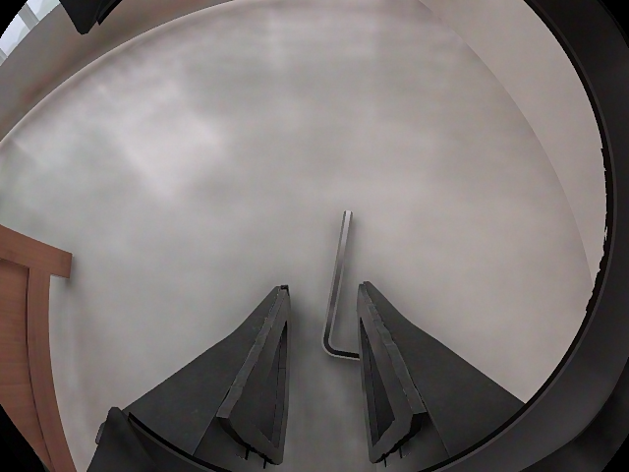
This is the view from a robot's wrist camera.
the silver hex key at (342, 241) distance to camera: 10.8 cm
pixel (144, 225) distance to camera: 12.0 cm
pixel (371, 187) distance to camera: 11.9 cm
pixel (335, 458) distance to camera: 8.3 cm
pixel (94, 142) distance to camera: 14.7 cm
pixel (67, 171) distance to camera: 14.2 cm
